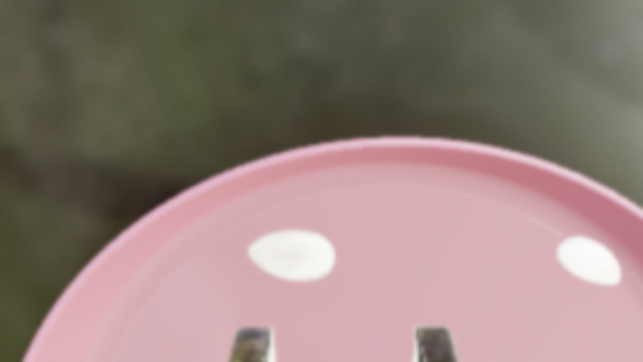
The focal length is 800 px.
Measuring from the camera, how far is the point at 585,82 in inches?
7.29

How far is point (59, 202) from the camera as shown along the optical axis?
0.646 feet

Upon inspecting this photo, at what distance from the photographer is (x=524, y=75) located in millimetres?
185

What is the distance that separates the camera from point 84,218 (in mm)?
198

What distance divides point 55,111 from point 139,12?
0.032 m

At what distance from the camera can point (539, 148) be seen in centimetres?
19.1

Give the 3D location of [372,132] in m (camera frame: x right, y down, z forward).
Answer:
(0.012, -0.012, 0.190)

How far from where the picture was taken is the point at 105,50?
0.604ft

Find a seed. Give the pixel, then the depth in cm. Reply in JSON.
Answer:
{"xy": [587, 256], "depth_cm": 19.3}

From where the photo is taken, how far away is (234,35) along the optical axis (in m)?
0.183

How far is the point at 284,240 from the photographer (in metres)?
0.194

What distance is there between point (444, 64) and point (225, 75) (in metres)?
0.051

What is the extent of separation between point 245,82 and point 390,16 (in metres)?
0.037

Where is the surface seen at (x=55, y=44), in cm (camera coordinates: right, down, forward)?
(-6.1, -3.2, 18.4)
